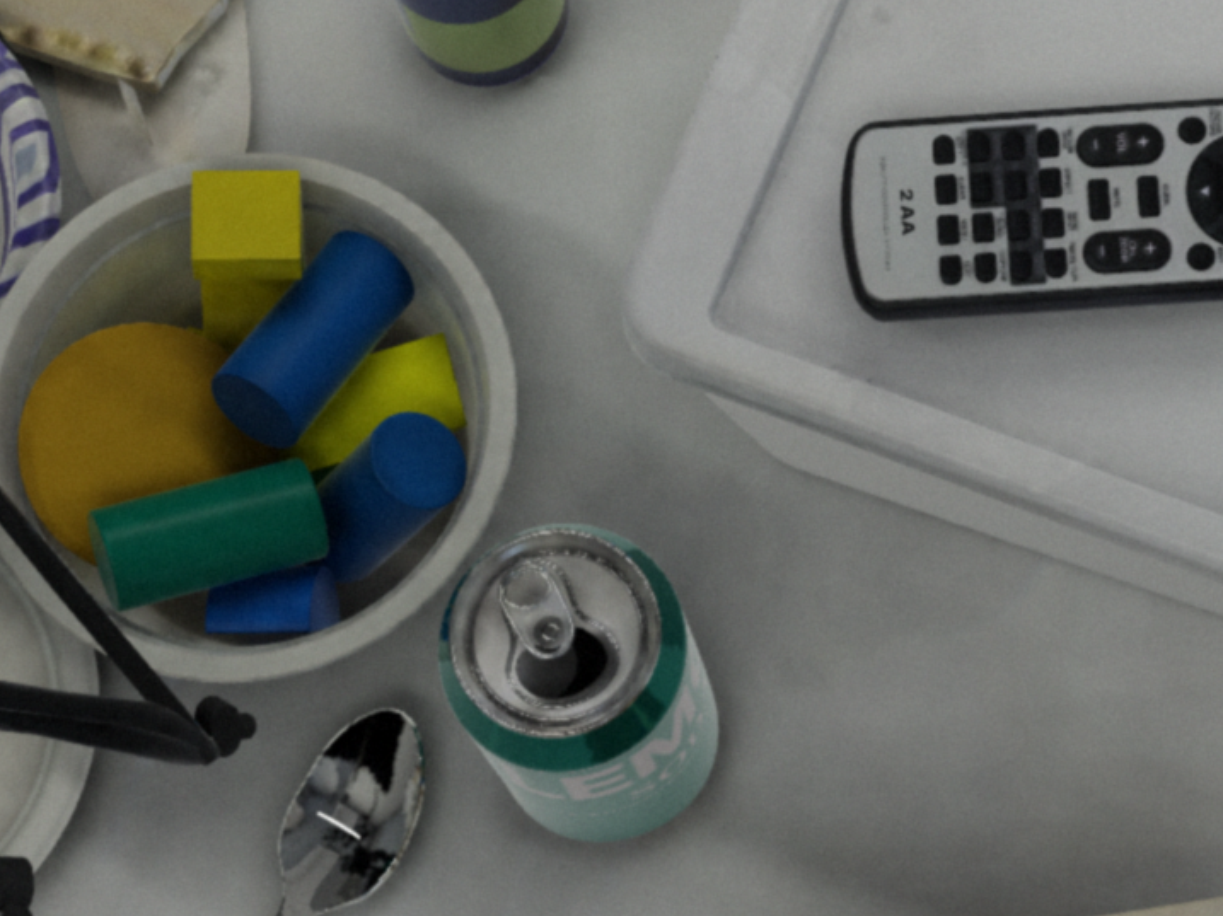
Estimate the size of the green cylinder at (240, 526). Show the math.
True span: about 6.3 cm
Endpoints: (97, 563), (322, 505)
Span in pixels = sqrt((322 - 97)^2 + (563 - 505)^2) = 232 px
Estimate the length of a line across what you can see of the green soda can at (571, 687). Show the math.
True span: about 6.2 cm
Endpoints: (471, 738), (689, 629)
Span in pixels = sqrt((689 - 471)^2 + (738 - 629)^2) = 244 px
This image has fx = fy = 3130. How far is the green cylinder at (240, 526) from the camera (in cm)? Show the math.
Depth = focal length * true span / span in pixels = 3130 * 6.3 / 232 = 85.0 cm
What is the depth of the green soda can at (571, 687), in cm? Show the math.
Depth = focal length * true span / span in pixels = 3130 * 6.2 / 244 = 79.5 cm
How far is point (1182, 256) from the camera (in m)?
0.779
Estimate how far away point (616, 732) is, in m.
0.794
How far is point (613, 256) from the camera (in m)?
0.940
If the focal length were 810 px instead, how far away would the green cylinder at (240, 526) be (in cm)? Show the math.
Depth = focal length * true span / span in pixels = 810 * 6.3 / 232 = 22.0 cm
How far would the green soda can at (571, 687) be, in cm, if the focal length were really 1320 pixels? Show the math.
Depth = focal length * true span / span in pixels = 1320 * 6.2 / 244 = 33.5 cm
